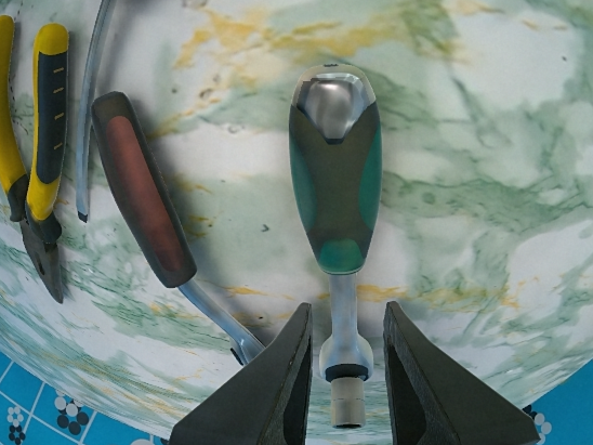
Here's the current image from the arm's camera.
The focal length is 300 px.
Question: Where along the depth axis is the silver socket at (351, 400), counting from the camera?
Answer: around 125 millimeters

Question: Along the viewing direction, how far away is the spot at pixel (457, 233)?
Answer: around 103 millimeters

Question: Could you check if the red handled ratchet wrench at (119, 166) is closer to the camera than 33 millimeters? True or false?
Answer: false

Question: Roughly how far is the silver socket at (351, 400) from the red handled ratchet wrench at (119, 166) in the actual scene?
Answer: around 134 millimeters

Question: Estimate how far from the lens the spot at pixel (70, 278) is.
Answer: around 149 millimeters

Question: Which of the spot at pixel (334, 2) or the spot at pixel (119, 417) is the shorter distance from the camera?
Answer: the spot at pixel (334, 2)

